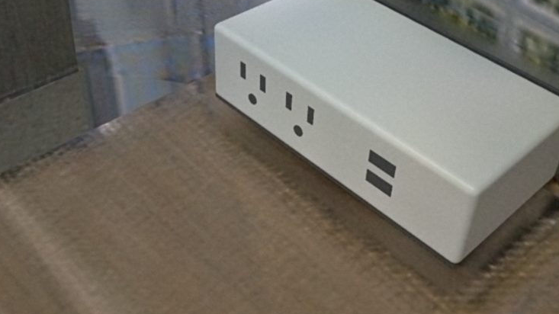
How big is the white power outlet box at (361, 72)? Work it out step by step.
True span: about 14.4 cm
Endpoints: (265, 3), (532, 195)
Span in pixels = sqrt((532 - 265)^2 + (195 - 3)^2) = 329 px
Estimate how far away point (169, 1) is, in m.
0.420
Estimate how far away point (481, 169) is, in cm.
25.1
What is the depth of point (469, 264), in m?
0.270
